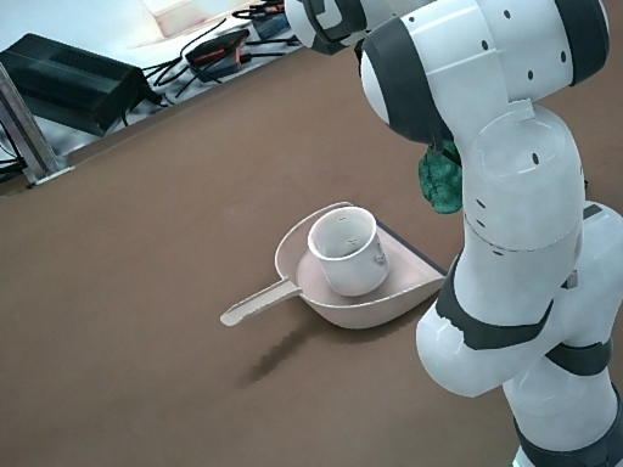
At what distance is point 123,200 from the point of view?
250.4cm

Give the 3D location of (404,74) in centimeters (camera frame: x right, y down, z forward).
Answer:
(7.8, -13.3, 137.1)

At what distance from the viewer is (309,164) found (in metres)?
2.428

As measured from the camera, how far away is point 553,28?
137.7 centimetres

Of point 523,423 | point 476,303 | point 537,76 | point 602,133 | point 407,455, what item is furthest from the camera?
point 602,133

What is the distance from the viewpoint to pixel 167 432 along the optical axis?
2.161 meters

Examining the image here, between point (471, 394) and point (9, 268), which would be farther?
point (9, 268)

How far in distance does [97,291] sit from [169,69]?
0.465 m

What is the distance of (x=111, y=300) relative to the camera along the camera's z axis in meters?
2.362

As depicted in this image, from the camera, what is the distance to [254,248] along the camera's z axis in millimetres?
2344

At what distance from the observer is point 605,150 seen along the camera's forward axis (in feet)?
7.422

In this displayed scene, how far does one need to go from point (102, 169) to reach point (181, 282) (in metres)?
0.317

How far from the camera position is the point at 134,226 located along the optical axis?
8.055ft

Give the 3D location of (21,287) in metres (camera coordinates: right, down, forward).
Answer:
(-0.433, 0.081, 2.441)

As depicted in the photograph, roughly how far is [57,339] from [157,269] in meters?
0.175

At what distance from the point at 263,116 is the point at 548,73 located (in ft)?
3.874

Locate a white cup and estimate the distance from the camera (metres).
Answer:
(366, 259), 2.176 metres

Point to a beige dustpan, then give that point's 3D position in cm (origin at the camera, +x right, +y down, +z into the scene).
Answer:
(419, 273), at (14.5, 5.3, 221.1)

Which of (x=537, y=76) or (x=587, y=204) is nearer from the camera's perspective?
(x=537, y=76)
